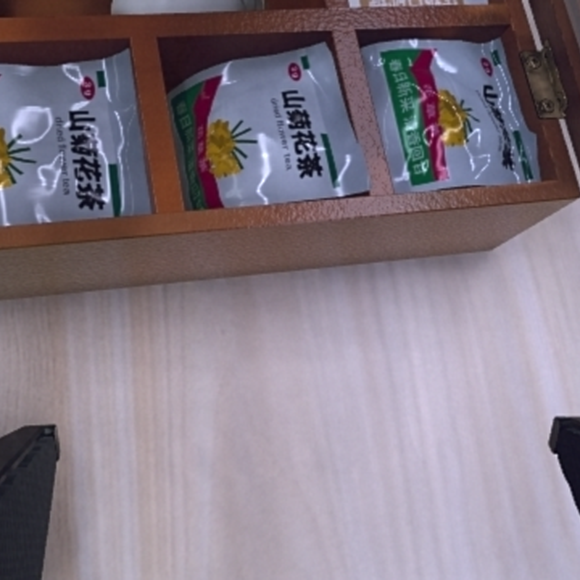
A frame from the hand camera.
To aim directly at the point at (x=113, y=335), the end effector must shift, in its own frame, down.
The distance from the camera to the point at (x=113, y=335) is 23 centimetres.
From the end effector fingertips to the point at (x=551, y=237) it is 21 centimetres.
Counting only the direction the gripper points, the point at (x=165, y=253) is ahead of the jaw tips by 11 centimetres.
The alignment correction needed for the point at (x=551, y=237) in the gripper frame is 12 centimetres to the right and 3 centimetres down.
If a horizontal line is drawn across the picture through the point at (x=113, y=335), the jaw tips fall below it.
